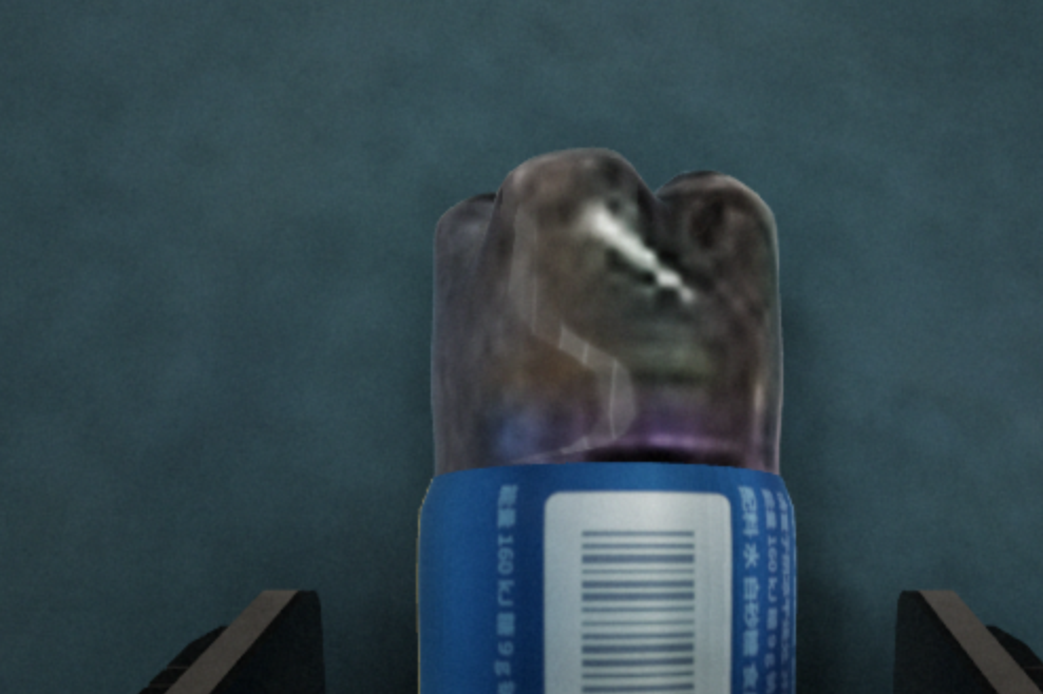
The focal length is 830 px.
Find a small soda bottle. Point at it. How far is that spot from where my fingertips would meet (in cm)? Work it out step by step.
Where the fingertips would meet: pixel (609, 629), depth ≈ 12.9 cm
Small soda bottle: pixel (602, 492), depth ≈ 10.4 cm
Forward = object depth - fingertip depth = 10.4 - 12.9 = -2.5 cm
Right of the fingertips ≈ 0.0 cm
Down from the fingertips ≈ -2.6 cm
Total distance = sqrt(forward^2 + right^2 + down^2) = sqrt((-2.5)^2 + 0.0^2 + (-2.6)^2) = 3.6 cm
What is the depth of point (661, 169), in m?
0.182
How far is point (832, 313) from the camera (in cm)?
17.3
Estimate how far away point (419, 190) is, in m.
0.180
